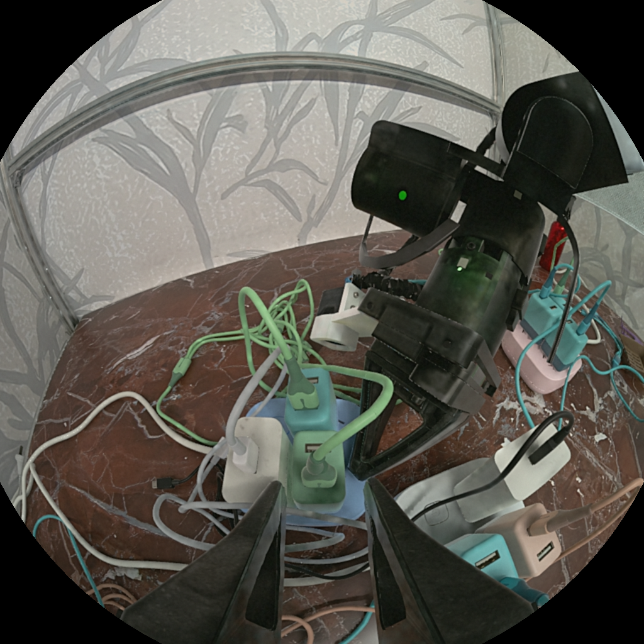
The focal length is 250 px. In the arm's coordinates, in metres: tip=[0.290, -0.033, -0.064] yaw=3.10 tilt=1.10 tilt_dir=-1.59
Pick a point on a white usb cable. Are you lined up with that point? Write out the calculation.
White usb cable: at (223, 452)
Where the gripper would land, going straight down: (325, 497)
Gap right in the picture ≈ -0.078 m
Gap up in the picture ≈ 0.040 m
Picture right, in the arm's axes = (cos(yaw), sin(yaw)) = (cos(3.10), sin(3.10)) = (-0.999, 0.042)
Picture up, in the arm's axes = (-sin(yaw), cos(yaw)) = (-0.042, -0.999)
Move = gap right × picture right + gap up × picture up = -0.078 × (-0.999, 0.042) + 0.040 × (-0.042, -0.999) = (0.076, -0.043) m
Goal = tip + move = (0.290, -0.033) + (0.076, -0.043) = (0.366, -0.076) m
Distance to move = √(0.076² + (-0.043)²) = 0.087 m
Lined up (within 0.02 m)? 0.087 ≥ 0.02, so no
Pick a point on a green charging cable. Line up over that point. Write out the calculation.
Green charging cable: at (295, 378)
Where the gripper would land, going straight down: (325, 497)
Gap right in the picture ≈ -0.011 m
Gap up in the picture ≈ 0.050 m
Picture right, in the arm's axes = (cos(yaw), sin(yaw)) = (cos(3.10), sin(3.10)) = (-0.999, 0.042)
Picture up, in the arm's axes = (-sin(yaw), cos(yaw)) = (-0.042, -0.999)
Move = gap right × picture right + gap up × picture up = -0.011 × (-0.999, 0.042) + 0.050 × (-0.042, -0.999) = (0.009, -0.050) m
Goal = tip + move = (0.290, -0.033) + (0.009, -0.050) = (0.299, -0.083) m
Distance to move = √(0.009² + (-0.050)²) = 0.051 m
Lined up already (within 0.02 m)? 0.051 ≥ 0.02, so no
